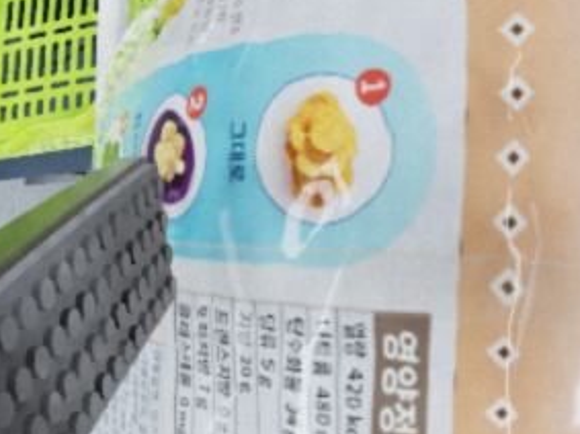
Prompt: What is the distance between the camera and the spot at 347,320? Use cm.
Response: around 9.8 cm

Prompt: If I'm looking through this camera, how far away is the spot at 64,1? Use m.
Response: around 0.601 m

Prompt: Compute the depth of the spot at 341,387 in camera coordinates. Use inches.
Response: around 3.9 in

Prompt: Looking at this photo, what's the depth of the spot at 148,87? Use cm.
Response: around 13.1 cm

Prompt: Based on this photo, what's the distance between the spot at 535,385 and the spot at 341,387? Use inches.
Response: around 1.1 in

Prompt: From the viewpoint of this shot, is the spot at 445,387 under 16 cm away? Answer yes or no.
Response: yes

